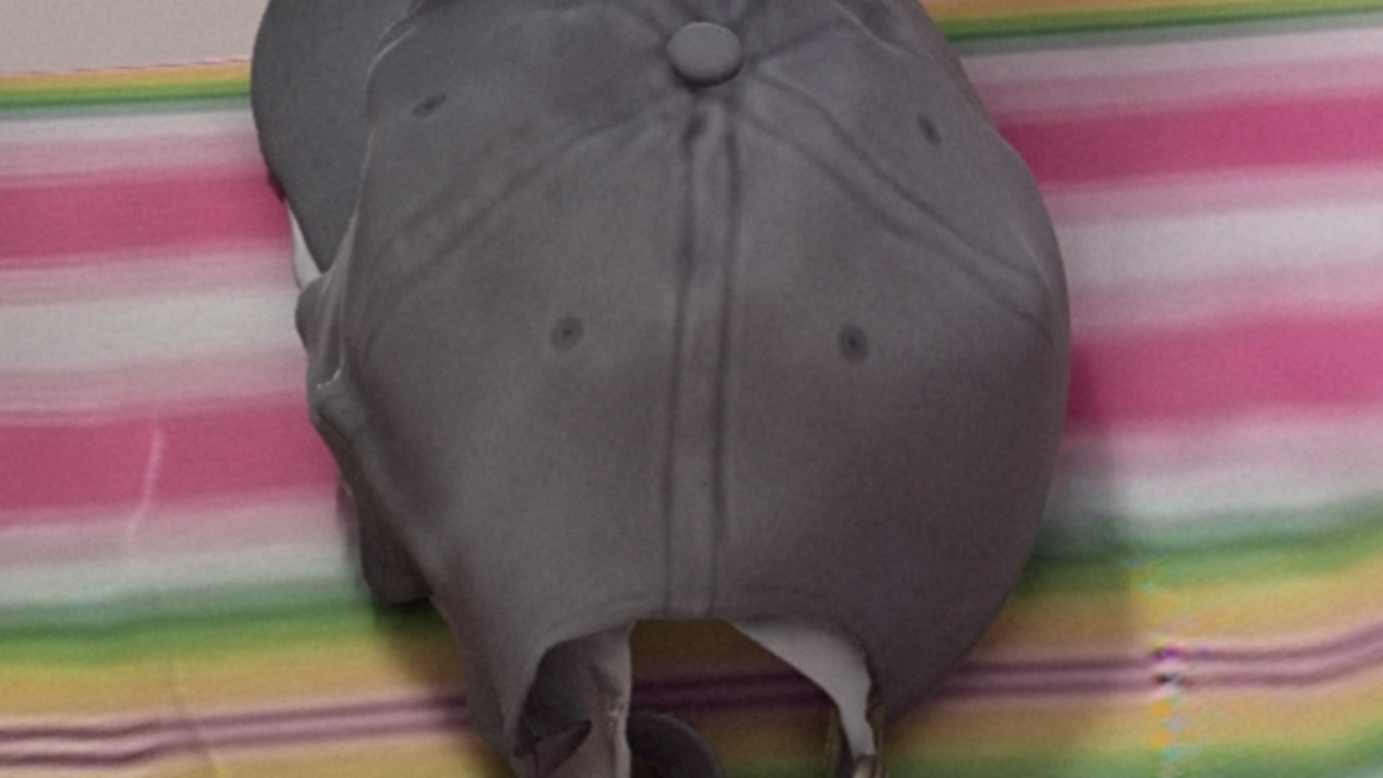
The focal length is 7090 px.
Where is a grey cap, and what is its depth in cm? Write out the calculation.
Pixel: (700, 102)
Edges: (308, 358), (1051, 223)
Apparent size = √((1051 - 308)² + (358 - 223)²) = 755 px
Physical size ≈ 15.3 cm
Distance = focal length × physical size / apparent size = 7090 × 15.3 / 755 = 143.7 cm
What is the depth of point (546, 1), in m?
1.412
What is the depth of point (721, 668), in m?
1.433
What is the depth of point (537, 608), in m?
1.361
